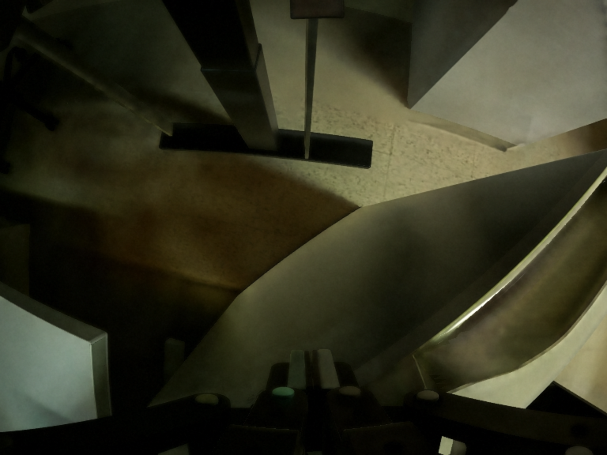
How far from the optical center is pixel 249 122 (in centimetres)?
58.0

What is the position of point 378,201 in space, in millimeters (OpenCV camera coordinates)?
(229, -81, 912)

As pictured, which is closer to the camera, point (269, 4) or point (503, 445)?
point (503, 445)

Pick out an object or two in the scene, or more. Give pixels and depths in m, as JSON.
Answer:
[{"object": "black chair", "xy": [11, 84], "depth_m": 0.736}]

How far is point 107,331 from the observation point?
2.962 feet

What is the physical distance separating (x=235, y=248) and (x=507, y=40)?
0.888m

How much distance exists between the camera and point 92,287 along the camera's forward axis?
2.951ft

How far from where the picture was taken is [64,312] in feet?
2.947

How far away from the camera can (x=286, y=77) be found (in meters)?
0.902

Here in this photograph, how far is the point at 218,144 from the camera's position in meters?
0.796

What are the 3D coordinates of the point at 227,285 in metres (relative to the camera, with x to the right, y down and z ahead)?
(-0.235, 0.179, 0.908)

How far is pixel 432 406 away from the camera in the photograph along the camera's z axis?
0.057m

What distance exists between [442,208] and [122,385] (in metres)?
1.204

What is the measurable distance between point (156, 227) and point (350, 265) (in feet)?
2.620

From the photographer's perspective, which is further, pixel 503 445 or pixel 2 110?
pixel 2 110

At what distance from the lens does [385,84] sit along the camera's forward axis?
0.908 m

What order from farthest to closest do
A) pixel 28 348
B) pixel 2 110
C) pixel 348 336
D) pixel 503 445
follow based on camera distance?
pixel 2 110
pixel 28 348
pixel 348 336
pixel 503 445

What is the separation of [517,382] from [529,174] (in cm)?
16.6
